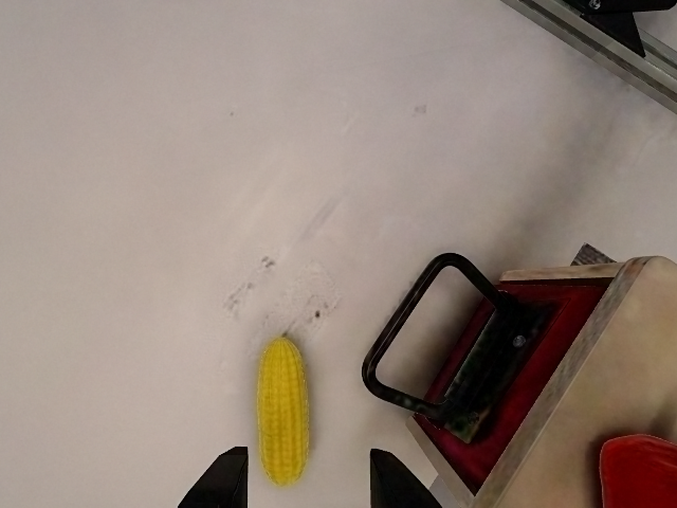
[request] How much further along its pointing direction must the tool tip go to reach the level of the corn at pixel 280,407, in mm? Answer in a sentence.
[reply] To be level with the corn at pixel 280,407, the gripper must still advance 62mm.
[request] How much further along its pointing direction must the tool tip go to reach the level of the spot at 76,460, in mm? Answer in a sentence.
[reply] To be level with the spot at 76,460, the gripper must still advance 93mm.
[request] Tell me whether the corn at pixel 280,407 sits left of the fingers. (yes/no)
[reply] Yes.
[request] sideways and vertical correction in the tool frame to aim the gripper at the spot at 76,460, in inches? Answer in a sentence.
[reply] The sideways and vertical offset from the gripper's axis to the spot at 76,460 is 6.5in left and 1.8in down.
